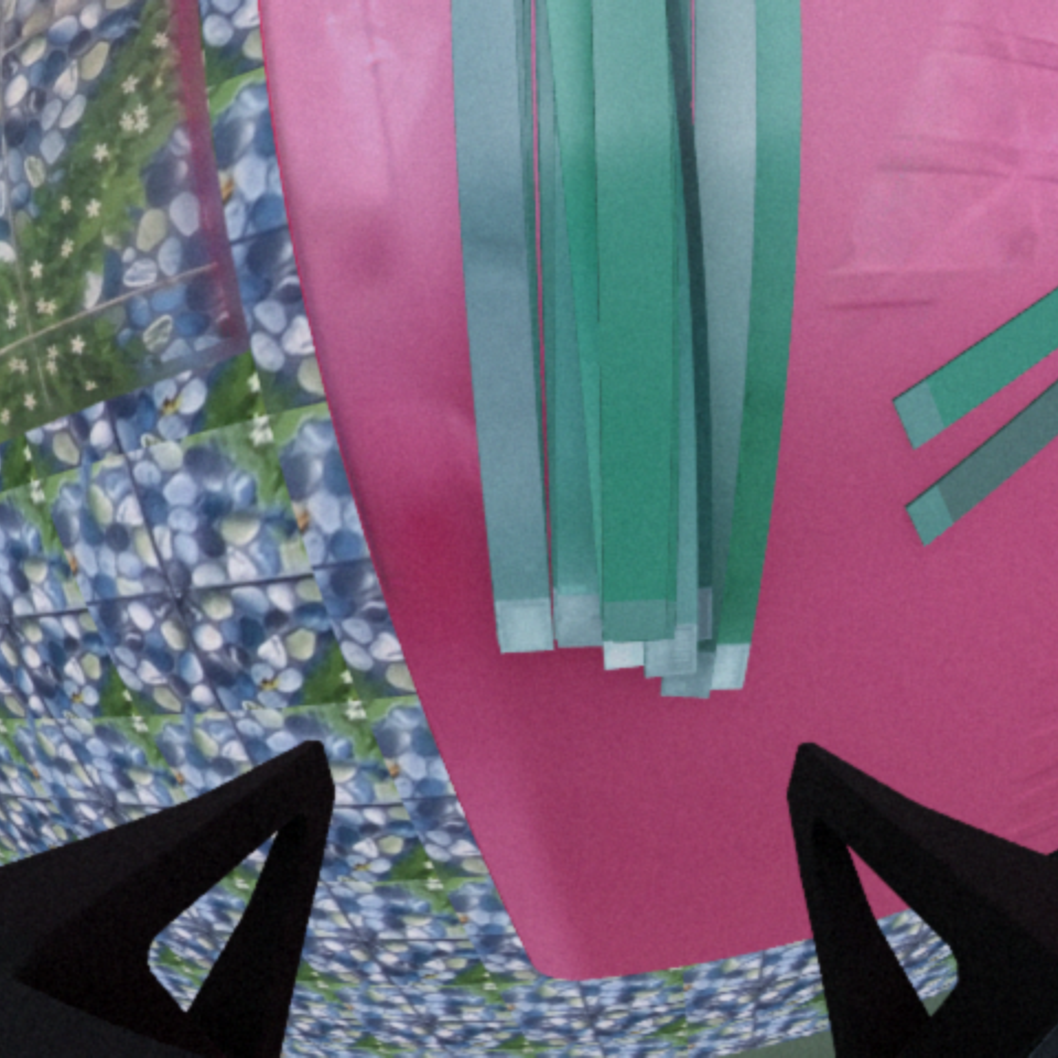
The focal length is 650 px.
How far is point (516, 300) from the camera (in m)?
0.158
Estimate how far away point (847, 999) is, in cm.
7.8
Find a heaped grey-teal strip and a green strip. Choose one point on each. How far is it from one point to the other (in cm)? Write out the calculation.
Heaped grey-teal strip: at (494, 234), depth ≈ 15.1 cm
Green strip: at (618, 100), depth ≈ 13.2 cm
Difference in the image plane ≈ 4.2 cm
Depth difference = 15.1 - 13.2 = 1.9 cm
Total distance = √(difference in the image plane² + depth difference²) = √(4.2² + 1.9²) = 4.6 cm
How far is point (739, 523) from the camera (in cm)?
18.9
